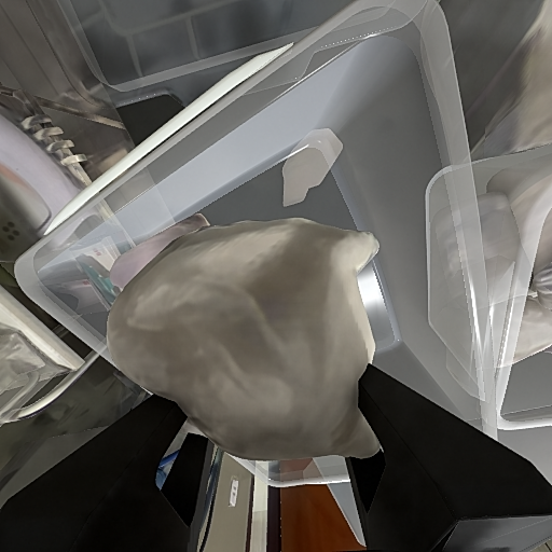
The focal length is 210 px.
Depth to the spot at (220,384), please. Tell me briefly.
The camera sees the spot at (220,384) at a depth of 5.1 centimeters.
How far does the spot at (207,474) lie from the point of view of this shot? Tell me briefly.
The range from the camera to the spot at (207,474) is 8.1 centimeters.
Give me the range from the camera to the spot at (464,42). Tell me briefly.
The z-distance from the camera to the spot at (464,42) is 14.8 centimeters.
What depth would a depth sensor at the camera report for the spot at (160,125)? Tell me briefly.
The distance from the camera to the spot at (160,125) is 20.7 centimeters.
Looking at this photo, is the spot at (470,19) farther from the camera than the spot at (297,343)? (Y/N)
Y
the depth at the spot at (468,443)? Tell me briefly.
The spot at (468,443) has a depth from the camera of 4.0 centimeters.
